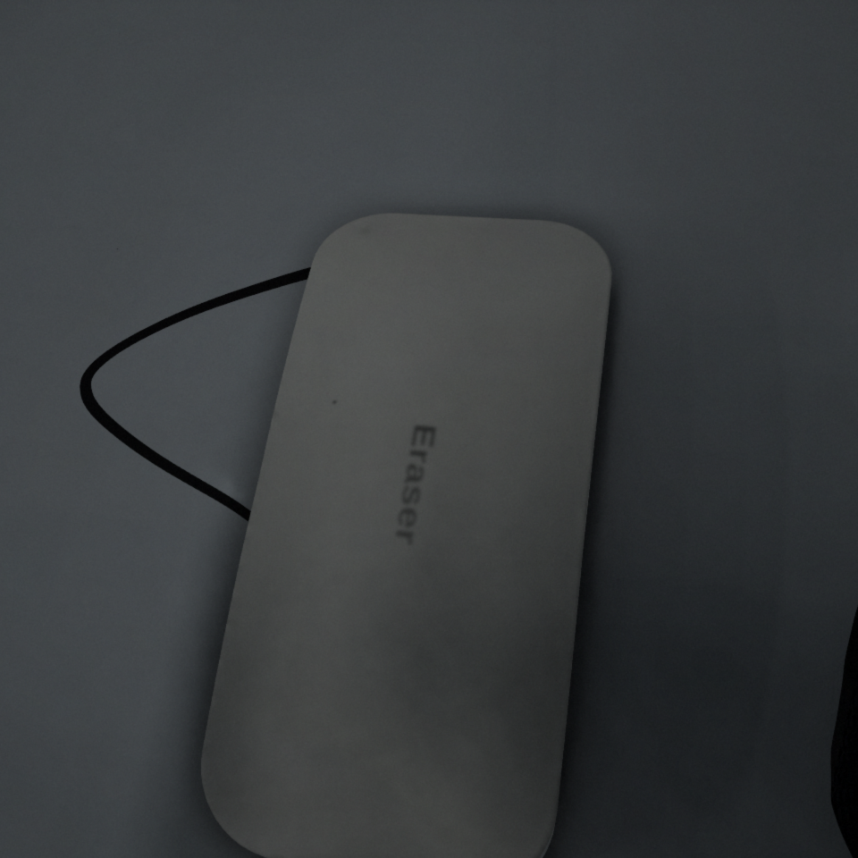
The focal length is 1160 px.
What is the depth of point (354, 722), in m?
0.193
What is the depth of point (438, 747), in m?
0.189
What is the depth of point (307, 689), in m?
0.197
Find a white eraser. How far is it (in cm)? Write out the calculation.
Pixel: (388, 618)
Opposite edges: (248, 522), (582, 557)
Span in the image = √((582 − 248)² + (557 − 522)²) = 336 px
Actual span ≈ 5.9 cm
Depth = focal length × actual span / span in the image = 1160 × 5.9 / 336 = 20.4 cm
